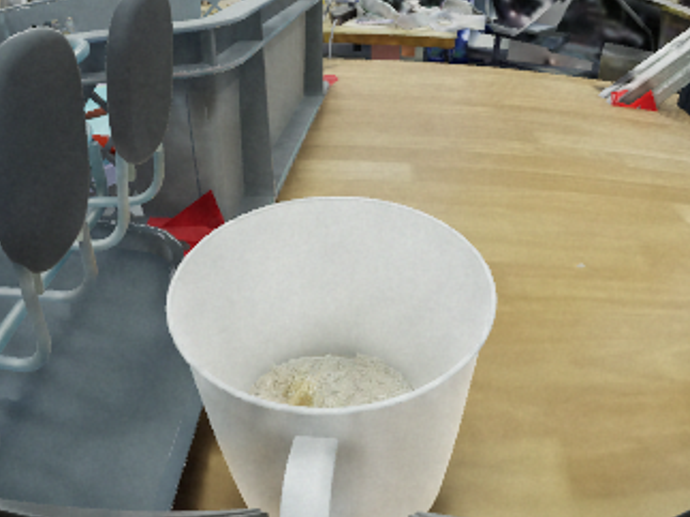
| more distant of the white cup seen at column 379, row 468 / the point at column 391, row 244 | the point at column 391, row 244 |
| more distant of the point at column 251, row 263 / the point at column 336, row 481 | the point at column 251, row 263 |
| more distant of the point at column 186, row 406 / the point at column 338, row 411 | the point at column 186, row 406 |
